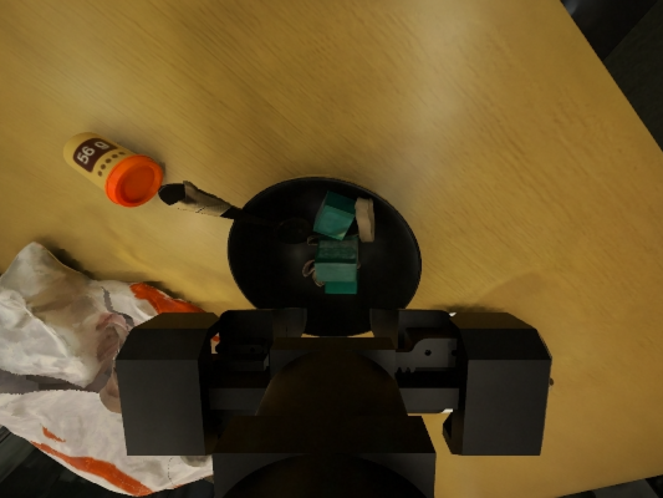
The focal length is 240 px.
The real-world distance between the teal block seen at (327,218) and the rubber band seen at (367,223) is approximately 0.039 m.
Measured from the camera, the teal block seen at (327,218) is 0.226 m away.
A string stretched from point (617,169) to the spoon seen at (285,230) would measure 0.311 m.
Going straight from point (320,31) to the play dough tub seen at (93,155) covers 0.212 m.
